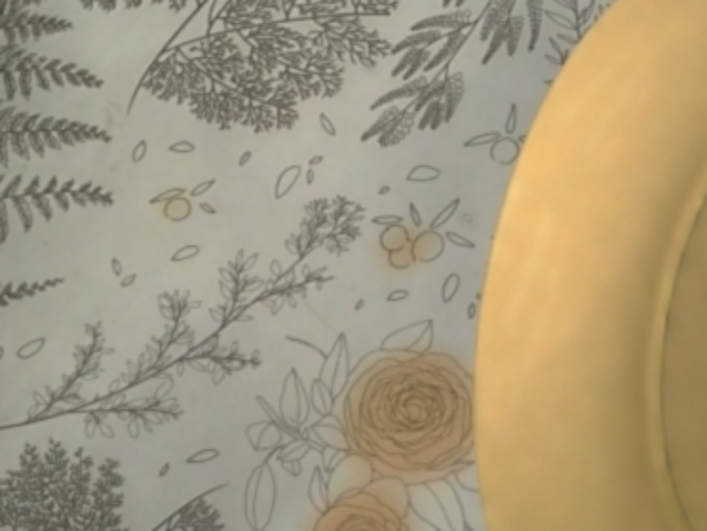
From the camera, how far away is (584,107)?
127.9 cm

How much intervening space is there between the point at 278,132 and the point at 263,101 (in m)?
0.011

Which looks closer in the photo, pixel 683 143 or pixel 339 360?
pixel 683 143

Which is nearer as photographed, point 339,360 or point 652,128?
point 652,128

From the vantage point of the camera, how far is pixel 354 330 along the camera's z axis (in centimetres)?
146.6

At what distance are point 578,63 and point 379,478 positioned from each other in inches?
7.91

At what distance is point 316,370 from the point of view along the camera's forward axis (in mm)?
1462

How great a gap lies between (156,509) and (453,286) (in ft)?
0.348

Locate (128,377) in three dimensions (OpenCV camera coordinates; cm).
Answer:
(-6.3, 3.1, 146.3)

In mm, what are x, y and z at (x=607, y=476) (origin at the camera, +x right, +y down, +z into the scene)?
(62, 52, 1279)

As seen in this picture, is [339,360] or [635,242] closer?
[635,242]

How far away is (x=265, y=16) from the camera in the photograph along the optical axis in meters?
1.509

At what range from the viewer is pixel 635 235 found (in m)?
1.275

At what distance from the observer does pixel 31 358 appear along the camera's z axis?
4.813 feet

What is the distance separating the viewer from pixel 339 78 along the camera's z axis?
4.920ft

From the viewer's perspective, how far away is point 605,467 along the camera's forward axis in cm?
127.8

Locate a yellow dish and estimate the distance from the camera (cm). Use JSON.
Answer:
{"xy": [631, 396], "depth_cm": 128.0}

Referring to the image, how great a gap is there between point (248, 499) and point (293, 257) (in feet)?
0.244
